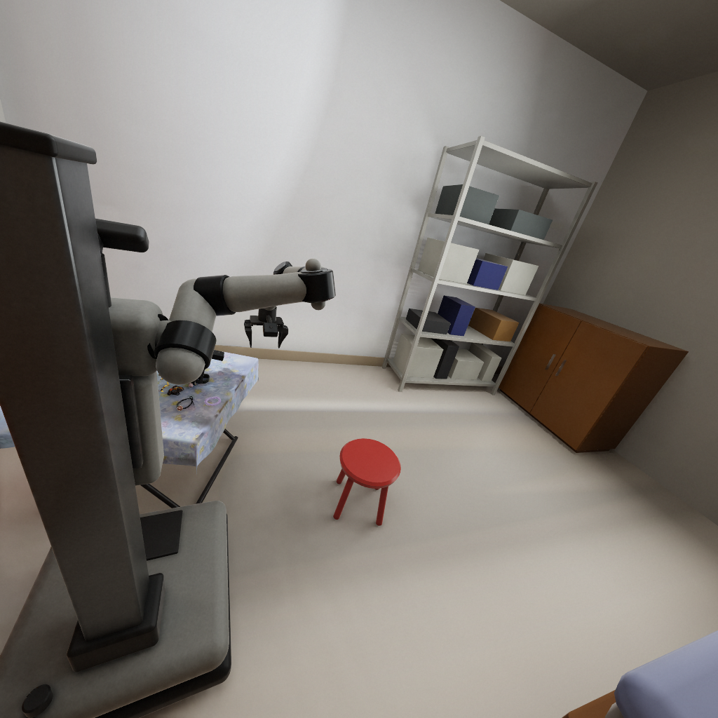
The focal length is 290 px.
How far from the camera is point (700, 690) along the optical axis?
1.905 ft

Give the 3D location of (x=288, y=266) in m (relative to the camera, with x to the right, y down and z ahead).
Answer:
(-0.215, -0.281, 0.896)

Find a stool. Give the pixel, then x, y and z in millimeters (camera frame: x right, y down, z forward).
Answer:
(383,462), at (107, 459, 1305)

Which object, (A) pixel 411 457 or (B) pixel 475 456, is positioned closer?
(A) pixel 411 457

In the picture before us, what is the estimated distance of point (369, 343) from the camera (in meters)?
2.71

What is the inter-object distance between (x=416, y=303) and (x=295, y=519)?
1.99 metres

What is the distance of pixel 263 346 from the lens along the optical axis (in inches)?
96.29

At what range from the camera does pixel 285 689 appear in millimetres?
825

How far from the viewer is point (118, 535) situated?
21.27 inches

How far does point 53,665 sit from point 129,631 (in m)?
0.17

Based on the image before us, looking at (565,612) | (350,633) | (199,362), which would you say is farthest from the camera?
(565,612)

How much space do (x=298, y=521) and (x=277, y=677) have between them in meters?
0.48

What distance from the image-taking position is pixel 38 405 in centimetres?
39.4

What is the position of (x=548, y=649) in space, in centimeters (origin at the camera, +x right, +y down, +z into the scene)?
(67.5, 103.4, 104.7)

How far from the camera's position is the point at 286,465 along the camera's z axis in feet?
5.01

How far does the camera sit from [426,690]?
0.89 meters

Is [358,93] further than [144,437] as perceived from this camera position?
Yes

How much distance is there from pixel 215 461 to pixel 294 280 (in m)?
1.20
